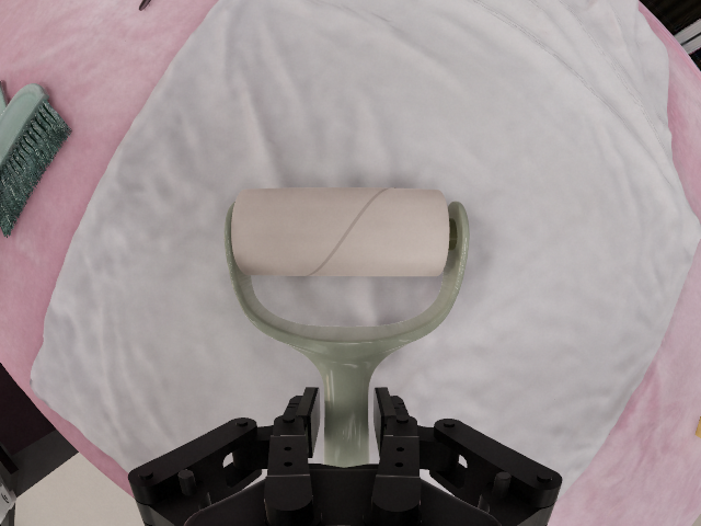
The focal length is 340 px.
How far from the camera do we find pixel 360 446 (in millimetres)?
147

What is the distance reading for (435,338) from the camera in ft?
0.64

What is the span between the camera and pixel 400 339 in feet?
0.48

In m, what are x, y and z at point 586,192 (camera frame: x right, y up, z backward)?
(0.166, 0.050, -0.197)

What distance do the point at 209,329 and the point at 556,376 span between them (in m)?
0.24

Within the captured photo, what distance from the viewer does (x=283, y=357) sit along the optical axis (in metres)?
0.20

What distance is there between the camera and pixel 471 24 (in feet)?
0.64

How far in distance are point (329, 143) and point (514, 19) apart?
7.11 inches

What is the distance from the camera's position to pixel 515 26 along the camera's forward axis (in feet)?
0.63

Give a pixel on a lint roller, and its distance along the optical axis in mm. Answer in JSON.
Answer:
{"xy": [341, 376], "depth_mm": 147}

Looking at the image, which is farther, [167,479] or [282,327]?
[282,327]

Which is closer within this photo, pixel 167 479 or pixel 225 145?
pixel 167 479

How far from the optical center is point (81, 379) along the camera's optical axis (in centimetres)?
19.6

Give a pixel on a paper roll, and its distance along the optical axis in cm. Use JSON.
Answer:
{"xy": [333, 240], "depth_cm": 14.9}

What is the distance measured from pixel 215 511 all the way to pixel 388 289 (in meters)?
0.15

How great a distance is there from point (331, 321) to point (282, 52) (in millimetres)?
178

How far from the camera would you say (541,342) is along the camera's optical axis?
20.0 cm

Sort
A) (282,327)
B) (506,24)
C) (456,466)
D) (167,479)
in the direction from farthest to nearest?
(506,24) → (282,327) → (456,466) → (167,479)

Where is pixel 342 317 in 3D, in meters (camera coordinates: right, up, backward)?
(-0.005, -0.032, -0.198)
